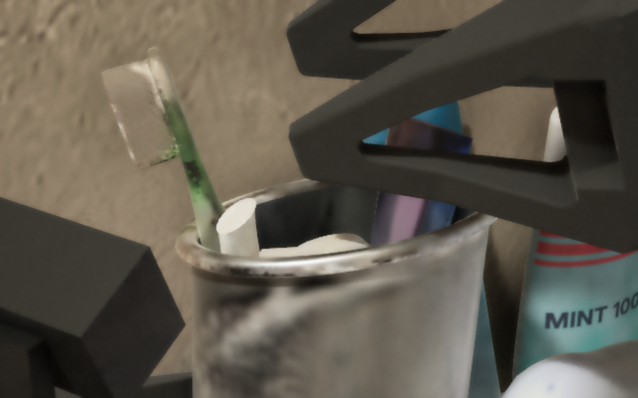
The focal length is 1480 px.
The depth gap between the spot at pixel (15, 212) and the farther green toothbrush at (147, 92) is 50 millimetres.
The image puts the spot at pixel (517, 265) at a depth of 488 millimetres.
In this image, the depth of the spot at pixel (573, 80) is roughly 299 millimetres.
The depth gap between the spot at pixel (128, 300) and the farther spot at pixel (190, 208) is 141 millimetres.
